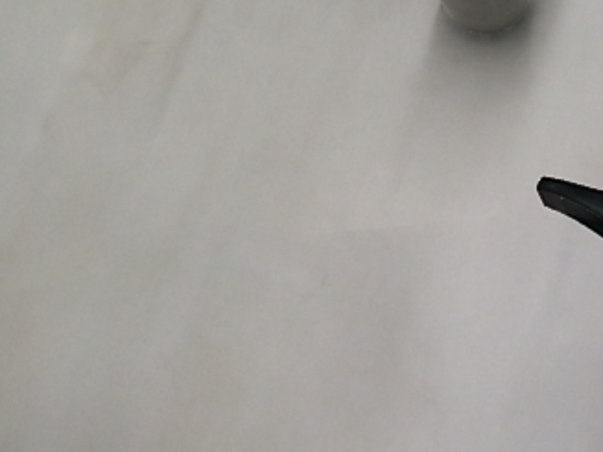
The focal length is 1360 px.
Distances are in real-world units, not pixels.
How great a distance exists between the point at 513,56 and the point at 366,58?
108 mm

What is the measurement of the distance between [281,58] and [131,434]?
0.292 meters

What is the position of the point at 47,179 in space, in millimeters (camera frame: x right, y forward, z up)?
(-189, 1034, 34)

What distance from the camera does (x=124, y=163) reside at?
40.23 inches

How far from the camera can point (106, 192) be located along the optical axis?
3.344 ft

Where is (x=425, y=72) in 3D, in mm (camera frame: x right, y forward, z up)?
(89, 981, 110)

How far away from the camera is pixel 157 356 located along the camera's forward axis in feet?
3.199

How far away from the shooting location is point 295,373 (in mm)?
946

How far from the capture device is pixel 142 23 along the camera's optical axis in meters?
1.049

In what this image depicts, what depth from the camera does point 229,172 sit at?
999mm

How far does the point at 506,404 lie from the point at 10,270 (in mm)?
379

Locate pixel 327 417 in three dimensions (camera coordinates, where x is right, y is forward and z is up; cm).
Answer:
(1.8, 93.2, -13.1)

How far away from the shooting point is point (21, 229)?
1029 mm

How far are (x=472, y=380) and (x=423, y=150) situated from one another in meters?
0.169

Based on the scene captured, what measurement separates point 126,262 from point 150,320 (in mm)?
47

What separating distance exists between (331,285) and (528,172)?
0.159m

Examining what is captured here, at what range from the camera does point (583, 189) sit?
0.665 m

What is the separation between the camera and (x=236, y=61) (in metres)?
1.021
